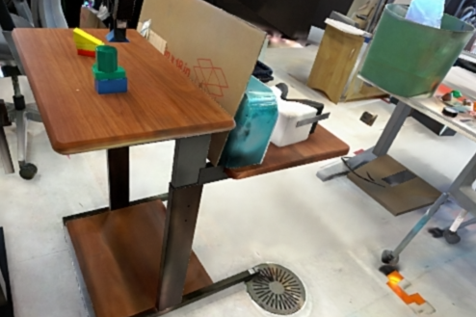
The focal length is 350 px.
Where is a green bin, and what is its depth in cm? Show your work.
Pixel: (400, 42)
Opposite edges: (380, 17), (452, 65)
Size in pixels = √((452 - 380)² + (65 - 17)²) = 87 px
Real size ≈ 33.5 cm
Distance = focal length × real size / size in pixels = 350 × 33.5 / 87 = 134.8 cm
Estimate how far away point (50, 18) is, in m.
1.338
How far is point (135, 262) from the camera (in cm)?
124.2
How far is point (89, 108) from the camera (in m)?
0.649
